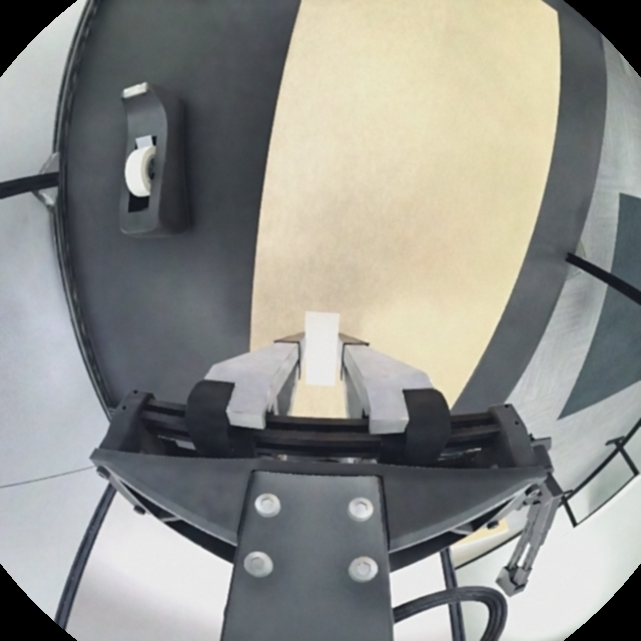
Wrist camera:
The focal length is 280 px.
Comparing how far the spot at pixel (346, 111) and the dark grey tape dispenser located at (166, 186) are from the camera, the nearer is the spot at pixel (346, 111).
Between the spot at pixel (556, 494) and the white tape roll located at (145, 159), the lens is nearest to the white tape roll located at (145, 159).
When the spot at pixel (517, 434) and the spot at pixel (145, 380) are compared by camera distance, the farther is the spot at pixel (145, 380).
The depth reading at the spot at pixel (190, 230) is 27.9 cm.
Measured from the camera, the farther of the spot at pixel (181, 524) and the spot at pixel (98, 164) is the spot at pixel (98, 164).
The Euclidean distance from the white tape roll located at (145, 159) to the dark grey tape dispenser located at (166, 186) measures 3.6 cm.
